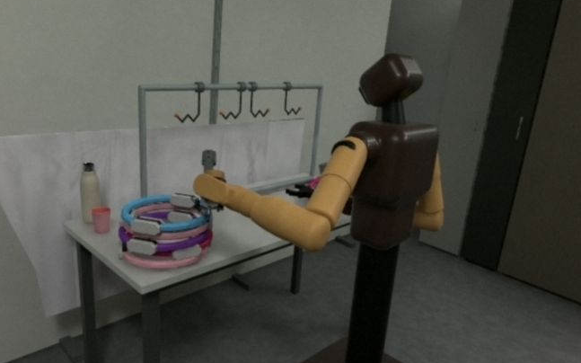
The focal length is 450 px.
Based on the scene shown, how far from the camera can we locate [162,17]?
200.9 centimetres

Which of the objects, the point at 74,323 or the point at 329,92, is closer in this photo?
the point at 74,323

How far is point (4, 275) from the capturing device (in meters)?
1.81

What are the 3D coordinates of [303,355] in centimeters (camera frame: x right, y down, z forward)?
(6.4, 83.0, 213.6)

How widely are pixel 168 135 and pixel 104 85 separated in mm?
337

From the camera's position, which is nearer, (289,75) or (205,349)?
(205,349)

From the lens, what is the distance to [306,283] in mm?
2794

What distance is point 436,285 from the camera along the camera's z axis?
2.91 metres

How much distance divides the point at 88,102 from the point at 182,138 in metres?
0.41

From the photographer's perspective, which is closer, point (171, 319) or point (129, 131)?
point (129, 131)

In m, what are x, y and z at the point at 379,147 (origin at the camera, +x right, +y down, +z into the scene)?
(0.249, -0.094, 1.260)

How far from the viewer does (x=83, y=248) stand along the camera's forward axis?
1.65 metres

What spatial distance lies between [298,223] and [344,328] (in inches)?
60.69

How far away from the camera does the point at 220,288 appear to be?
104.37 inches

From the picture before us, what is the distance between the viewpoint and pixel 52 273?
173.2cm

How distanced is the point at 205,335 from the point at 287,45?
5.374ft

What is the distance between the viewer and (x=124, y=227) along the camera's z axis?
1.38m
